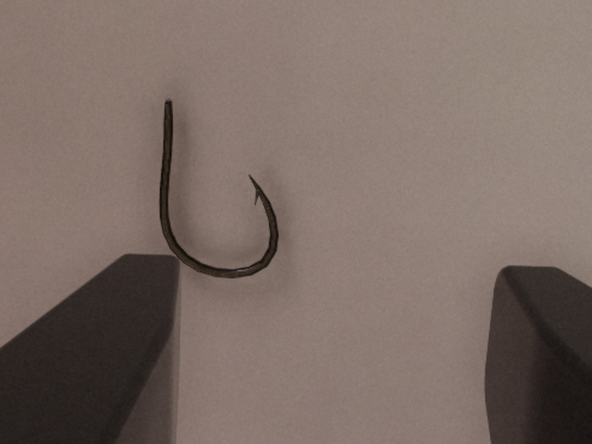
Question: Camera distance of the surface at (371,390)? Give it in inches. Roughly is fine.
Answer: The surface at (371,390) appears at a camera distance of 6 in.

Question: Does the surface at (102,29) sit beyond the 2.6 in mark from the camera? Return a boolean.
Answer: True

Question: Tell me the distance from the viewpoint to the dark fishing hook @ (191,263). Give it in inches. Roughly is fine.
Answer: The dark fishing hook @ (191,263) lies at roughly 5 in from the camera.

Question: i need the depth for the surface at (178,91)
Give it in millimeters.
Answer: The depth of the surface at (178,91) is 134 mm.

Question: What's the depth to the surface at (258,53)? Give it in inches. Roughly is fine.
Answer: The estimated depth of the surface at (258,53) from the camera is 5 in.

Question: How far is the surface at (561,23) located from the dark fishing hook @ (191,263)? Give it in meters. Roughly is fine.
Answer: The estimated distance from the dark fishing hook @ (191,263) to the surface at (561,23) is 0.04 m.

